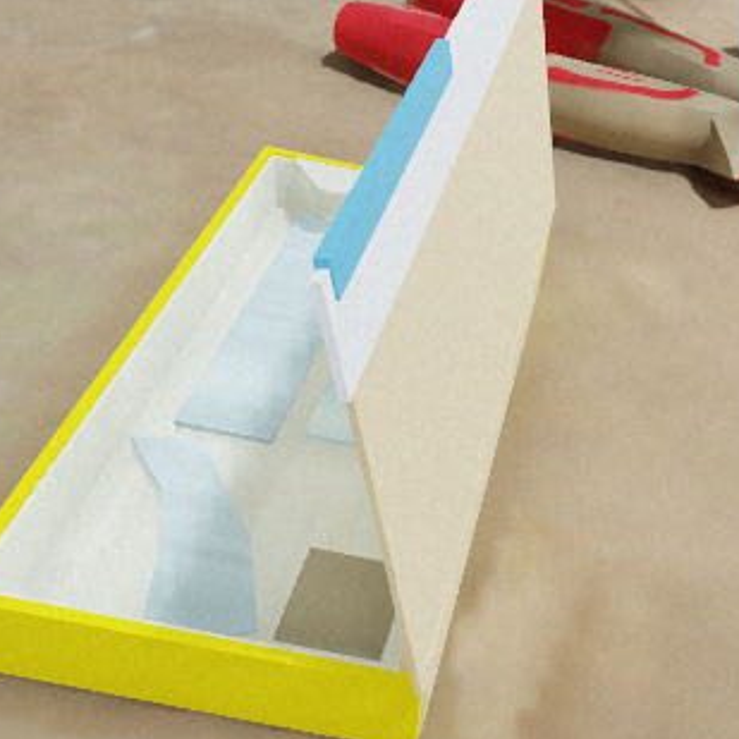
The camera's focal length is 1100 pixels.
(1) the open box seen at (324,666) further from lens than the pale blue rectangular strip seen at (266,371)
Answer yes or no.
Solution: no
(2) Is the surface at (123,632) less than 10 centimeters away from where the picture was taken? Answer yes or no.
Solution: no
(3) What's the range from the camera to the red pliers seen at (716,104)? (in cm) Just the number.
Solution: 25.0
